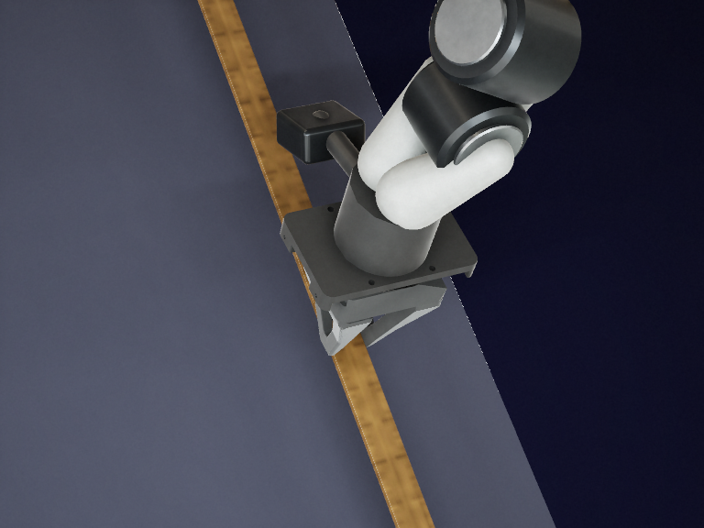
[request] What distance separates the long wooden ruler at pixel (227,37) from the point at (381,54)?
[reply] 0.5 feet
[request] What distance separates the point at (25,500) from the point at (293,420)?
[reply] 0.6 feet
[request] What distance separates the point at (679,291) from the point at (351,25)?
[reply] 1.0 feet
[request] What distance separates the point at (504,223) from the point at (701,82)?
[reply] 0.8 feet
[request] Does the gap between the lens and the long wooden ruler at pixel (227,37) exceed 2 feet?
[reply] Yes
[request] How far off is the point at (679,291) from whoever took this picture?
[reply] 4.6 feet
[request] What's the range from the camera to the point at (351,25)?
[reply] 4.6 feet
